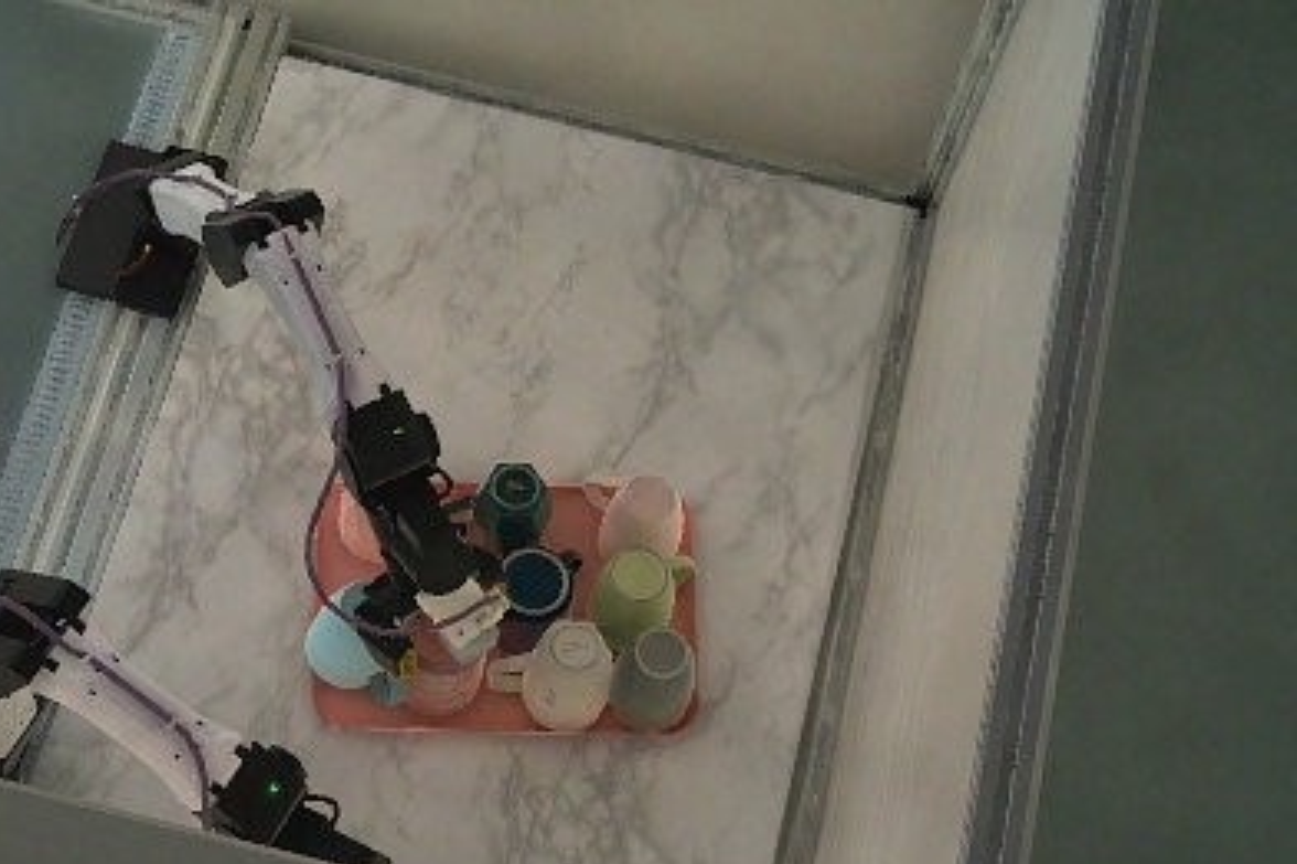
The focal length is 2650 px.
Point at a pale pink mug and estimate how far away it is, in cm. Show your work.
Location: (630, 514)
Opposite edges: (602, 519), (680, 514)
Apparent span = √((680 - 602)² + (519 - 514)²) = 78 px
Real span ≈ 8.0 cm
Distance = focal length × real span / apparent span = 2650 × 8.0 / 78 = 271.8 cm
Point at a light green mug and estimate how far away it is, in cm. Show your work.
Location: (633, 600)
Opposite edges: (602, 572), (671, 607)
Apparent span = √((671 - 602)² + (607 - 572)²) = 77 px
Real span ≈ 7.5 cm
Distance = focal length × real span / apparent span = 2650 × 7.5 / 77 = 258.1 cm
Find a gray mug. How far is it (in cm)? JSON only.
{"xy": [636, 673], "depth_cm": 251.4}
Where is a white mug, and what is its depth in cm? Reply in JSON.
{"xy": [554, 673], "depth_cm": 249.8}
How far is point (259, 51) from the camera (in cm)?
292.4
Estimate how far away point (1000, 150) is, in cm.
246.4
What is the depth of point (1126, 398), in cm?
370.3
